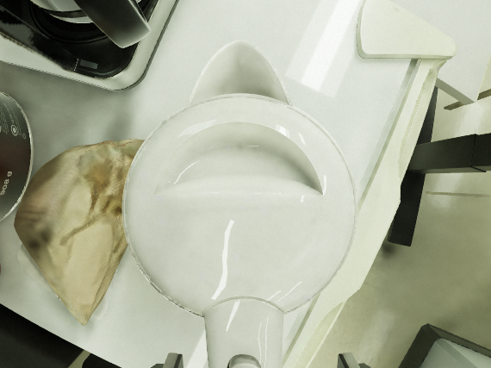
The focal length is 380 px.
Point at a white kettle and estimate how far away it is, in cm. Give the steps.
Pixel: (228, 252)
Opposite edges: (149, 282), (348, 165)
Size in the image = √((348 − 149)² + (282 − 165)²) = 231 px
True size ≈ 10.5 cm
Distance = focal length × true size / size in the image = 380 × 10.5 / 231 = 17.3 cm
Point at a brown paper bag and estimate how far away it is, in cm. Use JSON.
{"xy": [59, 199], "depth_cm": 29.8}
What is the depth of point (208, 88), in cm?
18.3
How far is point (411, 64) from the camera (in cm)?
36.1
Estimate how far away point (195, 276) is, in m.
0.163
